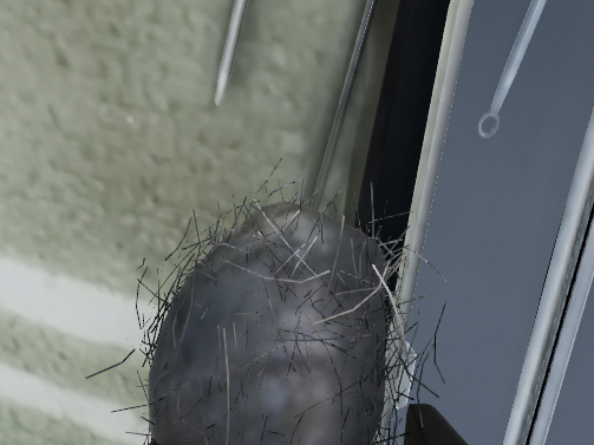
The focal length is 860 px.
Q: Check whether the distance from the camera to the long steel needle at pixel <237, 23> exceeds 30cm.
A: No
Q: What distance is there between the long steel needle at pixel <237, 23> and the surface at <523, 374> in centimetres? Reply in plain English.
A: About 8cm apart.
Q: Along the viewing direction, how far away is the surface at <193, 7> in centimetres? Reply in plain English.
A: Depth: 15cm.
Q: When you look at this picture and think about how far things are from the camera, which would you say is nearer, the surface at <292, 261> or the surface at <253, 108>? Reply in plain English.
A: Closer: the surface at <292, 261>
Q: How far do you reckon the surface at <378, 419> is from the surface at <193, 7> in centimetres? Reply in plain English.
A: Estimated: 9cm.
